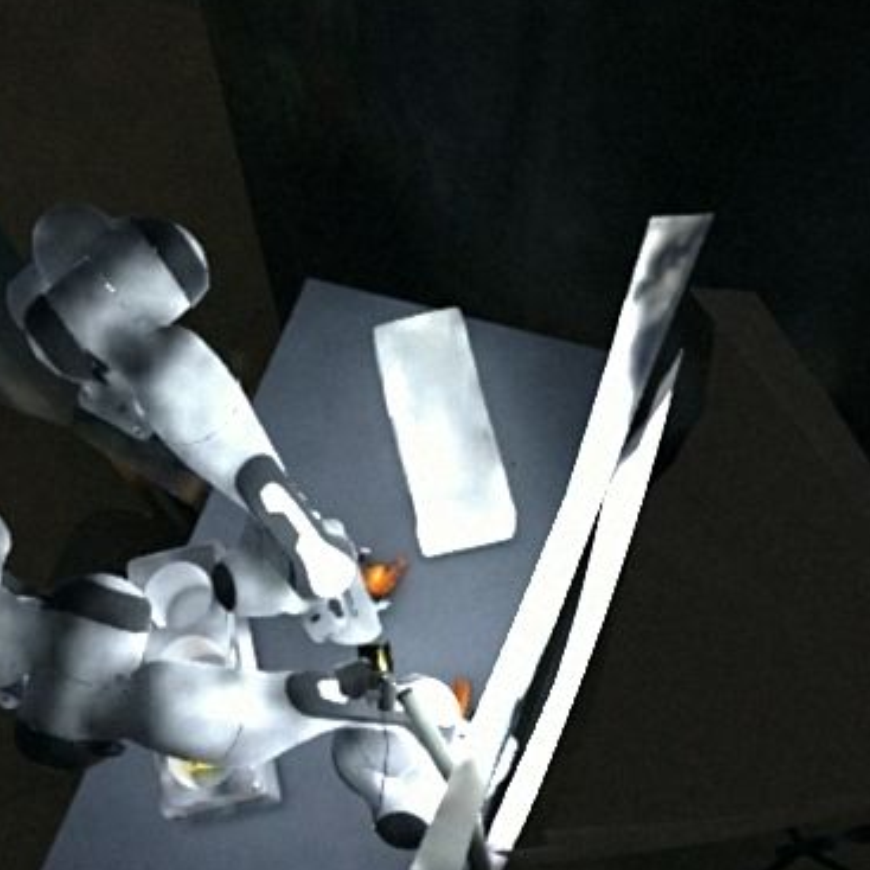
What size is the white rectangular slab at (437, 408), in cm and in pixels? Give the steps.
True size ≈ 40.3 cm
Edges: (414, 317), (472, 547)
Size in the image = √((472 - 414)² + (547 - 317)²) = 237 px
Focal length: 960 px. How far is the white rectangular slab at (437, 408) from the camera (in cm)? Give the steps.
Depth = focal length · true size / size in the image = 960 · 40.3 / 237 = 163.2 cm
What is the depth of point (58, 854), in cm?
145.0
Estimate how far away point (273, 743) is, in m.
1.063
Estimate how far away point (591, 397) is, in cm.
160.7
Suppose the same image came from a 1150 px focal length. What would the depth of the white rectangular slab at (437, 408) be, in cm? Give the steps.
Depth = focal length · true size / size in the image = 1150 · 40.3 / 237 = 195.5 cm
